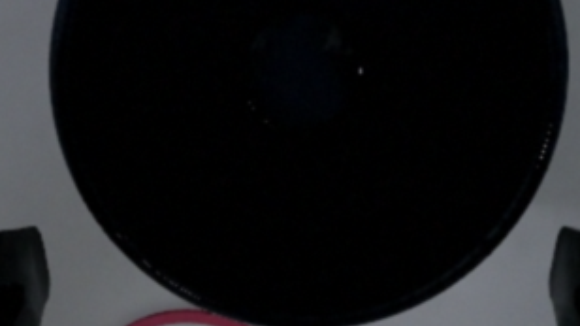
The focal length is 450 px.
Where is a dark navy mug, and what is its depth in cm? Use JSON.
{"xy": [388, 85], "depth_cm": 14.5}
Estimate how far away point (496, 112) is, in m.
0.09
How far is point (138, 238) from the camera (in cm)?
8.5
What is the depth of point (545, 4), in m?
0.07
